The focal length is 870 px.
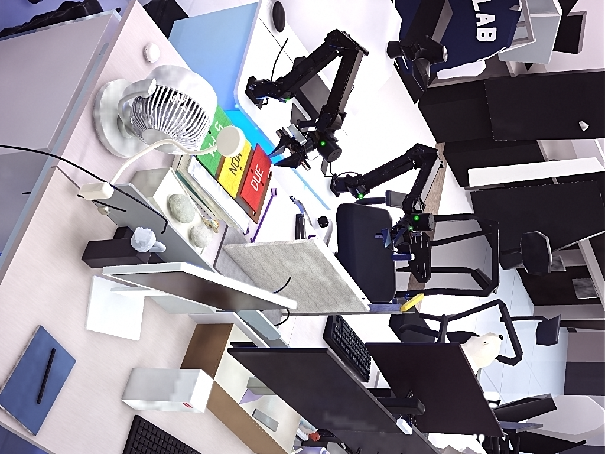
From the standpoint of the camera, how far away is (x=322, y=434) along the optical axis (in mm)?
2964

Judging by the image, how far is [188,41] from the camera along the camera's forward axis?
3.419 m

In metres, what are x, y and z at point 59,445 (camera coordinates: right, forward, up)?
(-0.573, 2.042, -0.515)

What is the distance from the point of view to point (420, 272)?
177.76 inches

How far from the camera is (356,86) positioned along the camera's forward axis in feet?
11.420

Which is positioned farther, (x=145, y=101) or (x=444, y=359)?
(x=444, y=359)

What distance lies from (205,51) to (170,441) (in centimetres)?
158.4

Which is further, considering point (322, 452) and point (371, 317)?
point (371, 317)

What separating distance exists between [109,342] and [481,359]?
2.659 meters

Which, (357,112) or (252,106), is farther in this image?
(357,112)

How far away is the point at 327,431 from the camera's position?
9.951 feet

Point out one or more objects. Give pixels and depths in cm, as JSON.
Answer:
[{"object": "brown board", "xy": [257, 216], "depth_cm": 265.3}, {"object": "red plaque", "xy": [255, 192], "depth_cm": 263.9}, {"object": "fan", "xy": [114, 114], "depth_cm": 223.1}]

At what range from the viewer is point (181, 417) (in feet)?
8.020

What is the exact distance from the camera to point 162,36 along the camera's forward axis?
2.487 m

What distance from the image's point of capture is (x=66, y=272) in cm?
209.9

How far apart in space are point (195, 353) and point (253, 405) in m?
0.239

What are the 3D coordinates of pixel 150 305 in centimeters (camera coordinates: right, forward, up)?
(-41.3, 236.3, -21.4)

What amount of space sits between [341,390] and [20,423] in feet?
2.747
